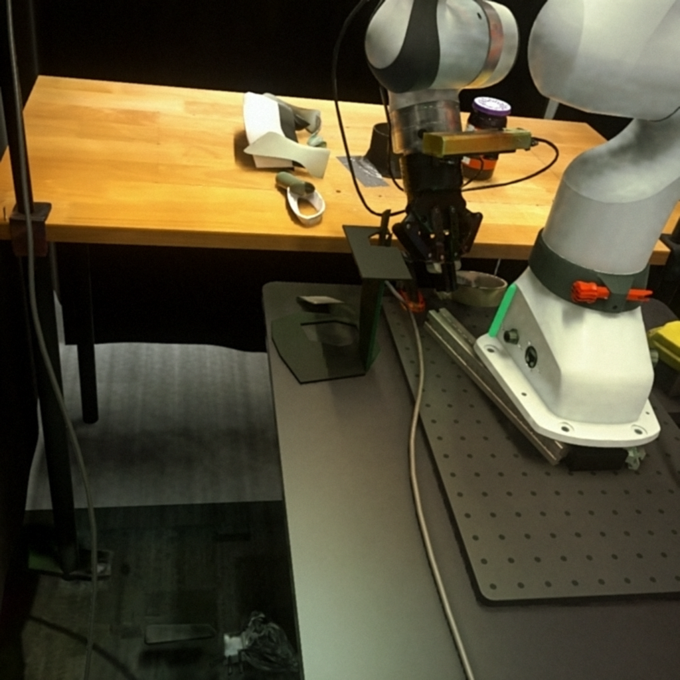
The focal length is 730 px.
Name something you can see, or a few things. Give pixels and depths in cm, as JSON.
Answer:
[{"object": "vr headset", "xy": [275, 129], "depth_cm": 119.7}, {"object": "handle", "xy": [301, 190], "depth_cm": 111.1}]

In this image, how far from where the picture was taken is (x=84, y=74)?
1.662 meters

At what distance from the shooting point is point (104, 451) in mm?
1805

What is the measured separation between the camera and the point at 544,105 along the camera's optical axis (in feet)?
6.230

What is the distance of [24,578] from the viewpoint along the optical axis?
1.497 meters

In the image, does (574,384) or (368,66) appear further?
(368,66)

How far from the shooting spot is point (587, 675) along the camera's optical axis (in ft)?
1.889

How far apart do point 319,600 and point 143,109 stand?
1.050 m

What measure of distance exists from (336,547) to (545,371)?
0.279 m

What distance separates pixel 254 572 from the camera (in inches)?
62.68

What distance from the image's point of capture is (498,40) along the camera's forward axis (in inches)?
31.05

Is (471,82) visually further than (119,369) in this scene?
No

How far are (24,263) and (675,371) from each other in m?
0.897

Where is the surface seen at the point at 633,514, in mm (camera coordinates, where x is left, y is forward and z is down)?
(-285, 708, 170)

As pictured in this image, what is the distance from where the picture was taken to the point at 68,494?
136.1cm

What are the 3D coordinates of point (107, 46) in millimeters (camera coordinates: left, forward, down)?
(525, 1640, -661)

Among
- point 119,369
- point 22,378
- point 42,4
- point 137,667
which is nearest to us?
point 137,667

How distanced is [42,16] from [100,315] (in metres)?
0.781
